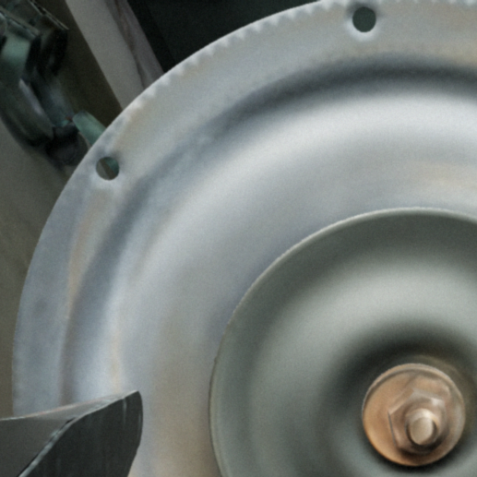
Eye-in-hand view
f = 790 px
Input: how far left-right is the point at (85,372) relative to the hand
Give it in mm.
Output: Left: 56 millimeters.
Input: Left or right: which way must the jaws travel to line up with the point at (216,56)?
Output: Left.
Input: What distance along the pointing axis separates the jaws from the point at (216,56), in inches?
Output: Around 0.5 inches.
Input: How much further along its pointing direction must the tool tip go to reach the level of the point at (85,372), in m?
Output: Around 0.014 meters.
